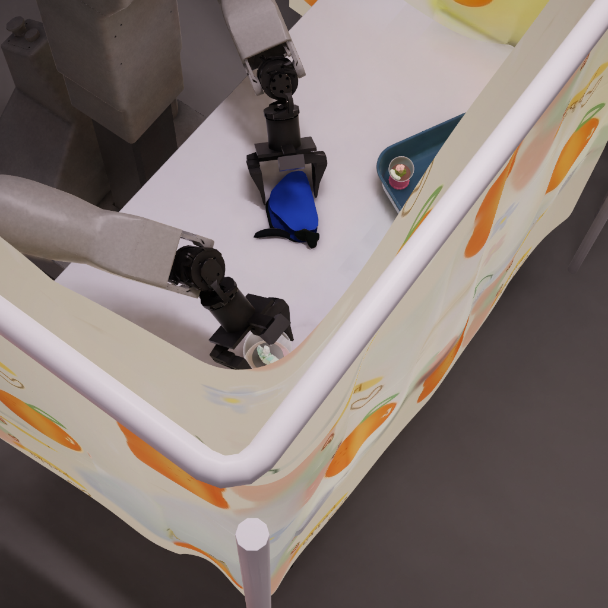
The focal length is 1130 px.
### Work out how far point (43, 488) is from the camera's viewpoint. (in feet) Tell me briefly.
The distance between the lens and point (43, 488) is 8.4 feet.

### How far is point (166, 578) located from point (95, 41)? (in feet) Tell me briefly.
Point (166, 578) and point (95, 41) are 4.0 feet apart.

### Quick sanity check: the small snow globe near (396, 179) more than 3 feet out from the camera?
Yes

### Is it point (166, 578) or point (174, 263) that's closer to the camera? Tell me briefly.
Between point (166, 578) and point (174, 263), the one closer to the camera is point (174, 263).

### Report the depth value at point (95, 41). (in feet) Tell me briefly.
The camera is separated from point (95, 41) by 6.1 feet.

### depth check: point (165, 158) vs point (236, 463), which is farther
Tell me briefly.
Of point (165, 158) and point (236, 463), the one sitting further away is point (165, 158).

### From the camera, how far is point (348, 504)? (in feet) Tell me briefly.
Point (348, 504) has a depth from the camera of 8.4 feet.

